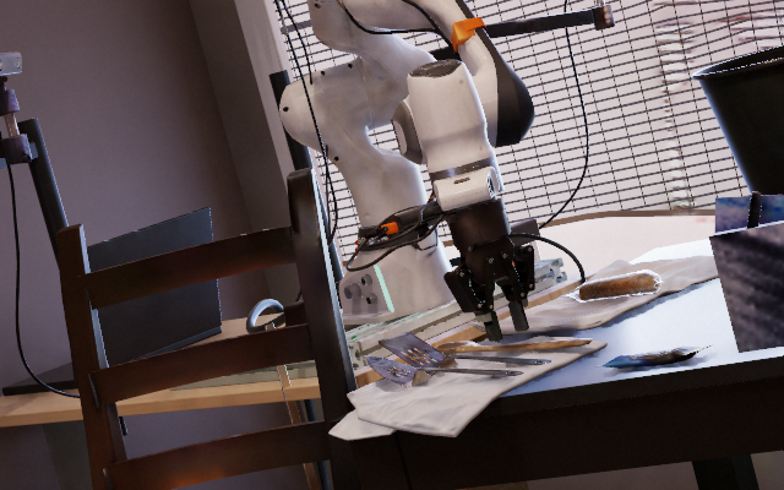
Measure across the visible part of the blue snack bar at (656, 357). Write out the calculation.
Real size ≈ 12.7 cm
Edge pixels: (597, 366), (700, 351)
Apparent size = √((700 - 597)² + (366 - 351)²) = 104 px
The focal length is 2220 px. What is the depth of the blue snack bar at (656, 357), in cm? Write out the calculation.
Distance = focal length · real size / apparent size = 2220 · 12.7 / 104 = 271.1 cm
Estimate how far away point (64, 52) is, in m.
4.289
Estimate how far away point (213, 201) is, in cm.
459.0
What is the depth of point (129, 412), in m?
3.487
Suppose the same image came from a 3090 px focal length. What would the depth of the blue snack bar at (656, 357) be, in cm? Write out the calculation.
Distance = focal length · real size / apparent size = 3090 · 12.7 / 104 = 377.3 cm
